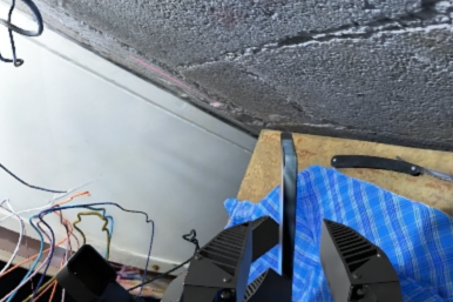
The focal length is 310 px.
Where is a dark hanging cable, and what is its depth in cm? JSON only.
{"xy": [39, 18], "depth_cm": 23.3}
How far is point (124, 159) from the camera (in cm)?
62.3
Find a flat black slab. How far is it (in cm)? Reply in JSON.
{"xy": [288, 206], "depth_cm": 18.7}
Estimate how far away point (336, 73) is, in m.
0.287
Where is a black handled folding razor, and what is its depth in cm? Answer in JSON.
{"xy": [376, 161], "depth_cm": 39.5}
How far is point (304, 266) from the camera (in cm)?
40.6
